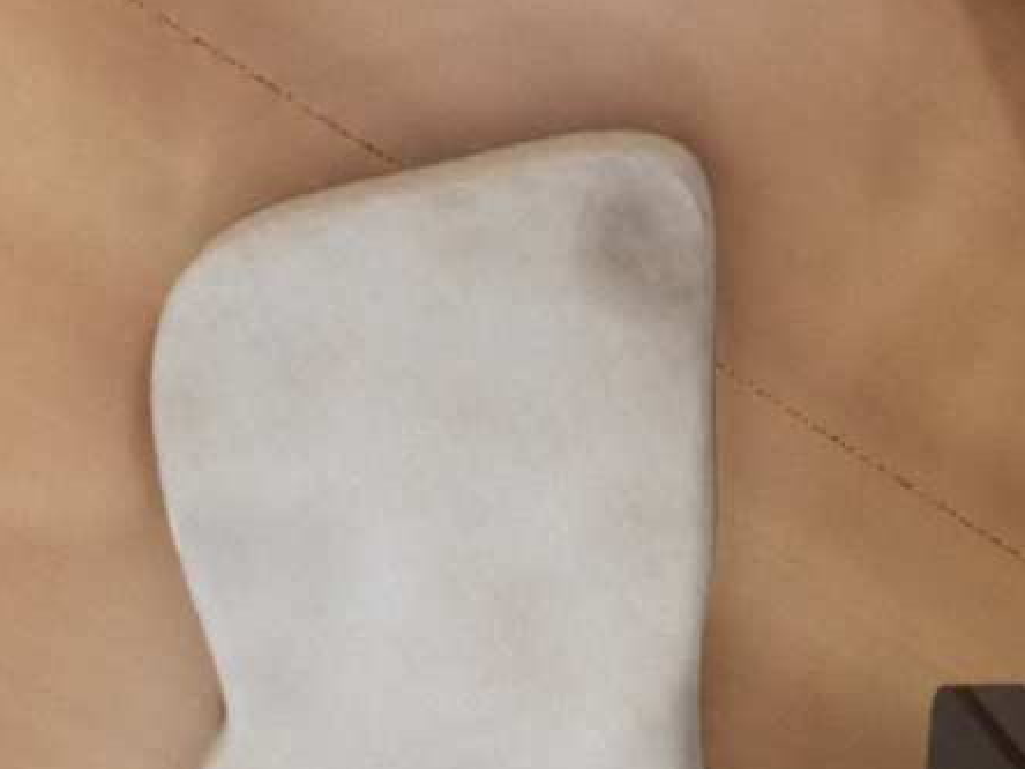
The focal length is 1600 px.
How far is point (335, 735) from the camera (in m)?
0.195
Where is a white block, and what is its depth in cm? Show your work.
Position in the image: (333, 476)
Edges: (182, 568), (713, 568)
Span in the image = 713 − 182 = 531 px
True span ≈ 6.3 cm
Depth = focal length × true span ÷ span in the image = 1600 × 6.3 ÷ 531 = 19.0 cm
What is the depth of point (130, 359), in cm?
20.7
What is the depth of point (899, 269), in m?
0.205
